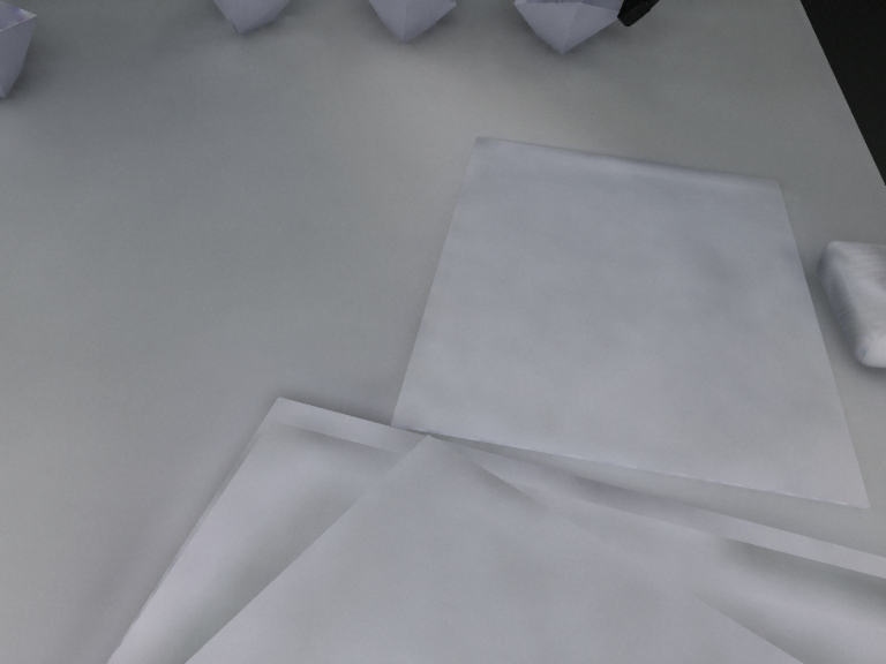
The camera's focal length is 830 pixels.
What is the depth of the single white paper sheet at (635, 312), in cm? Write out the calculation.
True size ≈ 21.8 cm
Opposite edges: (435, 277), (824, 345)
Size in the image = sqrt((824 - 435)^2 + (345 - 277)^2) = 395 px
Depth = focal length * true size / size in the image = 830 * 21.8 / 395 = 45.8 cm
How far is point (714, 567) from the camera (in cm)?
34.0
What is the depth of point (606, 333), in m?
0.45
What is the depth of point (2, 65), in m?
0.59
